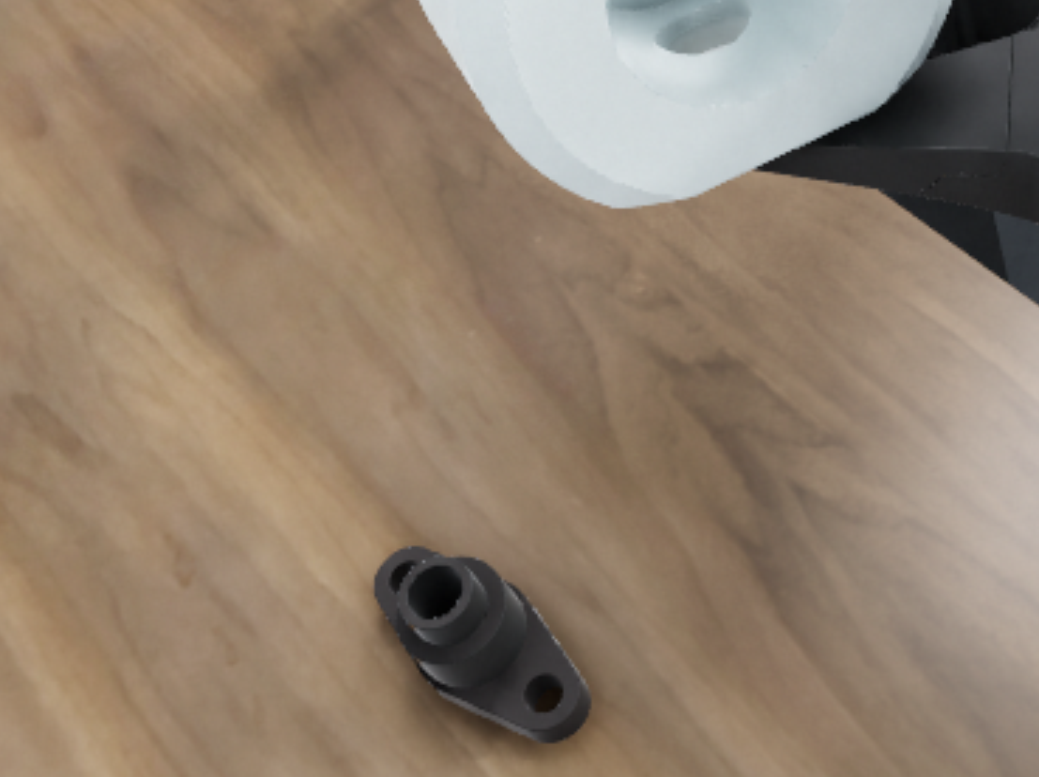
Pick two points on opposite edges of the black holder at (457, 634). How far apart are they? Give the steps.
Real size ≈ 4.9 cm
Opposite edges: (428, 681), (534, 608)
Size in pixels = √((534 − 428)² + (681 − 608)²) = 129 px
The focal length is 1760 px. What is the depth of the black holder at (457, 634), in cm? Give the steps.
Depth = focal length × real size / size in pixels = 1760 × 4.9 / 129 = 66.9 cm
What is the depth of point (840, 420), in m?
0.667
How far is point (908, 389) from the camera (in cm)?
66.3
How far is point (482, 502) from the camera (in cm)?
71.1
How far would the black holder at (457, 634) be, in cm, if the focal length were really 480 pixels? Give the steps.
Depth = focal length × real size / size in pixels = 480 × 4.9 / 129 = 18.2 cm
